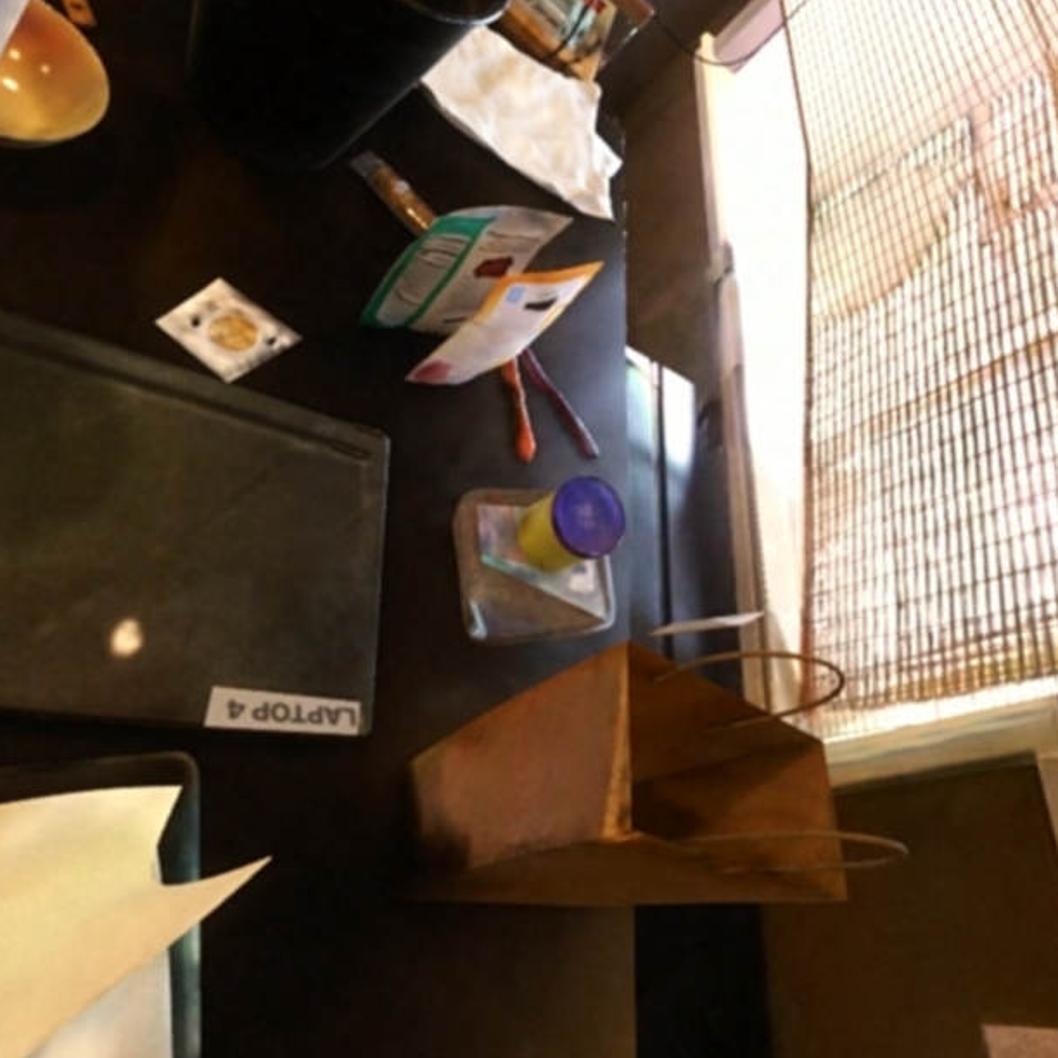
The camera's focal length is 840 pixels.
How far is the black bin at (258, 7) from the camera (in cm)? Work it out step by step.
Actual size ≈ 28.5 cm
Edge pixels: (193, 8), (506, 8)
Size in pixels = 506 − 193 = 313 px
Distance from the camera = focal length × actual size / size in pixels = 840 × 28.5 / 313 = 76.5 cm
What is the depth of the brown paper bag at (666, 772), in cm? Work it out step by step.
Actual size ≈ 34.3 cm
Edge pixels: (404, 772), (828, 772)
Size in pixels = 828 − 404 = 424 px
Distance from the camera = focal length × actual size / size in pixels = 840 × 34.3 / 424 = 68.0 cm
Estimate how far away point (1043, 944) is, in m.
1.021
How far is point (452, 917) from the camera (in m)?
0.696
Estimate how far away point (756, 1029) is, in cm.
128.9
